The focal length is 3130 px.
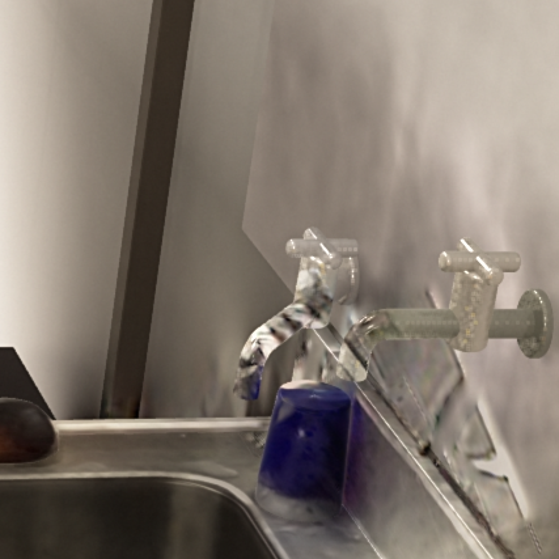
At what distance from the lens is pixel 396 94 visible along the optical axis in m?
2.699

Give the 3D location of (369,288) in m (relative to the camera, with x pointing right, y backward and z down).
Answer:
(0.079, -2.754, 0.008)

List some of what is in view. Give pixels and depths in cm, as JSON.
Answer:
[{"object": "blue beaker", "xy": [299, 415], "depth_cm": 269.1}]

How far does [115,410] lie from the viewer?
11.013 feet

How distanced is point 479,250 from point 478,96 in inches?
7.73

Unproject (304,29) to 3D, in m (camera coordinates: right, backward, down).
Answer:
(0.023, -2.909, -0.231)

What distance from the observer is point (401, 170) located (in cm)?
268.7

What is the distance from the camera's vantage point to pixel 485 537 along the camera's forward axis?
2.496 metres

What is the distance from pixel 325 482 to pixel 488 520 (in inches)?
9.53

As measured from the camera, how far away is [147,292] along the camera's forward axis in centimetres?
331.1

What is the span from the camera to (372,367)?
2748 mm

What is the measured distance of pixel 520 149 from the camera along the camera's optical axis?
245.8 cm

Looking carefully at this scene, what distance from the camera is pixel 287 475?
2.711m
